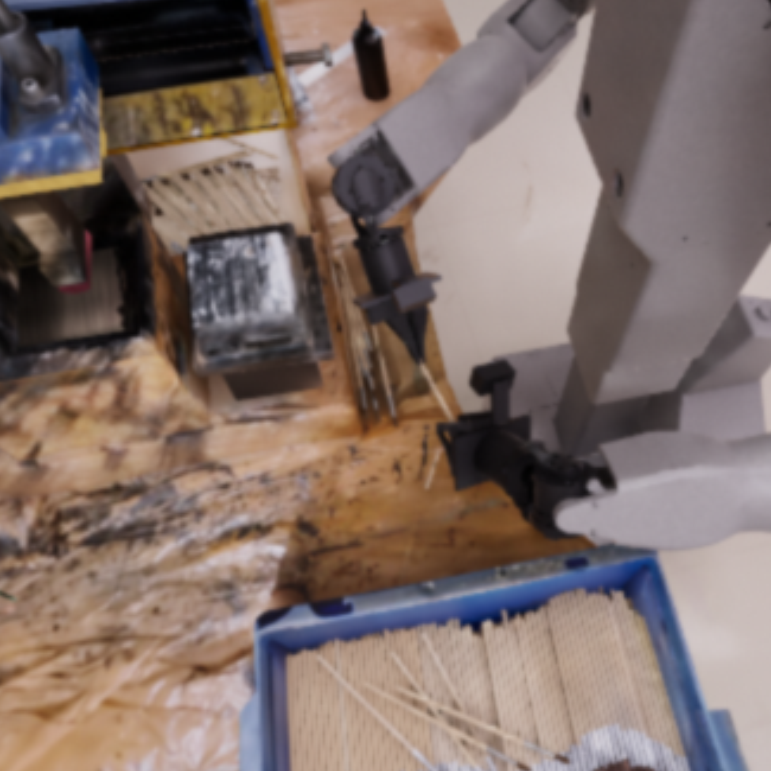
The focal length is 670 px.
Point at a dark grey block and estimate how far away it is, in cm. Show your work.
Pixel: (236, 292)
Edges: (243, 227), (269, 396)
Size in the image = sqrt((269 - 243)^2 + (396 - 227)^2) = 171 px
Real size: about 20.5 cm
Distance = focal length * real size / size in the image = 670 * 20.5 / 171 = 80.3 cm
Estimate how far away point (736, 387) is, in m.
1.321
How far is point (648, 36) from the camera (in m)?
0.587
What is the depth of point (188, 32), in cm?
59.8
